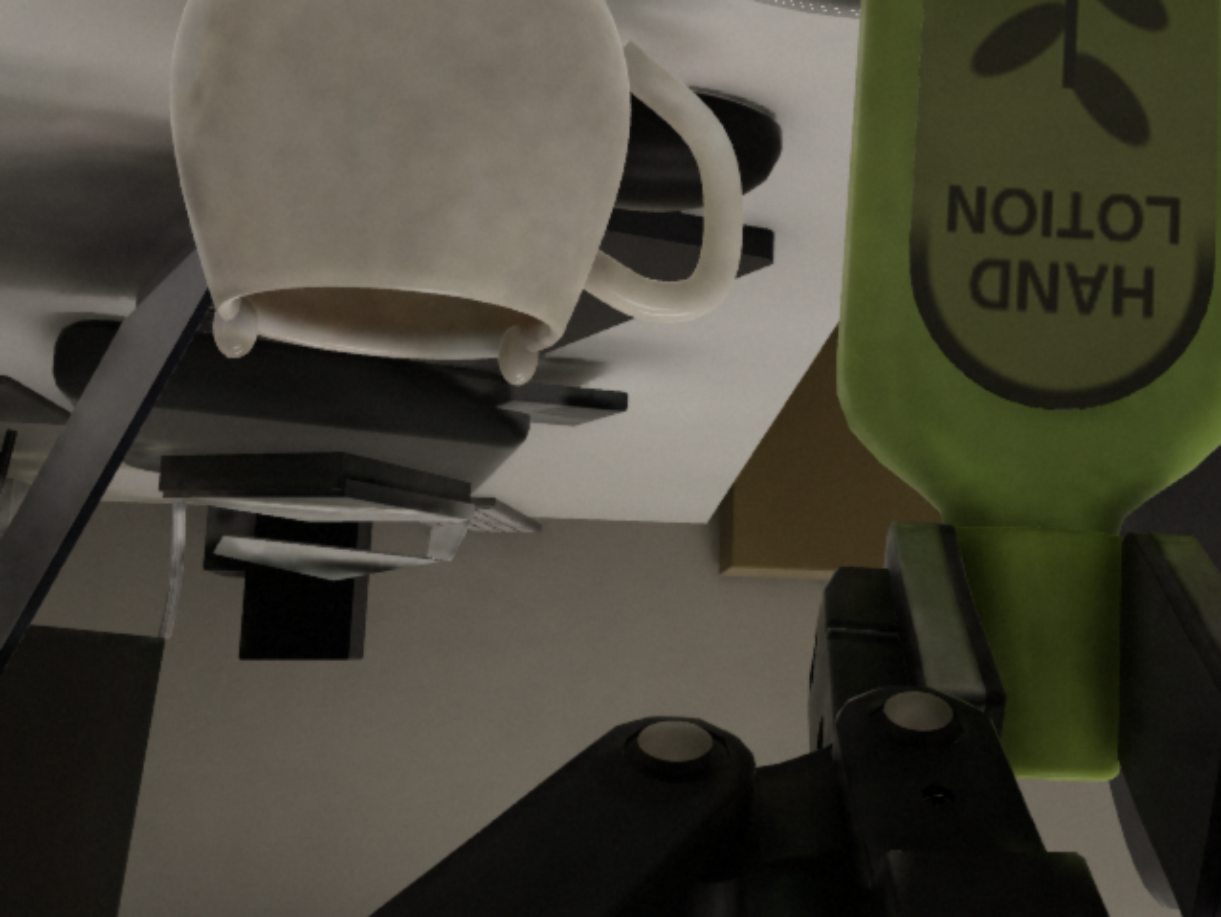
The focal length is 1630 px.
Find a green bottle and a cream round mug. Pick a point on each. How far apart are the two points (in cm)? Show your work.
Green bottle: at (1005, 184), depth ≈ 16.5 cm
Cream round mug: at (485, 94), depth ≈ 37.3 cm
Offset in the image plane ≈ 9.5 cm
Depth offset = 37.3 - 16.5 = 20.8 cm
Total distance = √(offset in the image plane² + depth offset²) = √(9.5² + 20.8²) = 22.9 cm
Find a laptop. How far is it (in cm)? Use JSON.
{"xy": [117, 393], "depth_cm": 64.4}
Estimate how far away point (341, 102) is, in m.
0.366
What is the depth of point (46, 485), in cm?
70.8
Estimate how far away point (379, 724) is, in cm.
194.2
